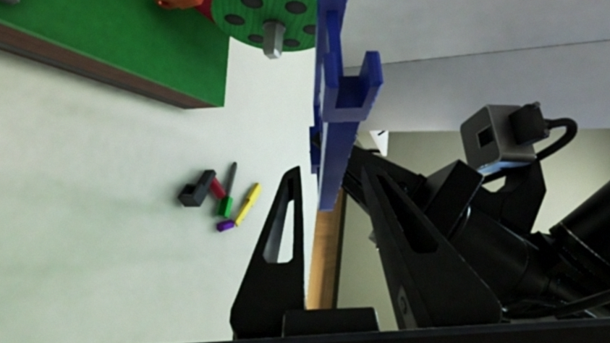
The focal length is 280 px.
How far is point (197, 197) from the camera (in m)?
0.282
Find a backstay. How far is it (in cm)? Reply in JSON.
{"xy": [341, 95], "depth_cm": 7.9}
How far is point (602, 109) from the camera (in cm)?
73.4
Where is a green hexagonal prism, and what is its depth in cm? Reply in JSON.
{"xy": [226, 204], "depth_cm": 33.4}
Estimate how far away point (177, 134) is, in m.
0.284
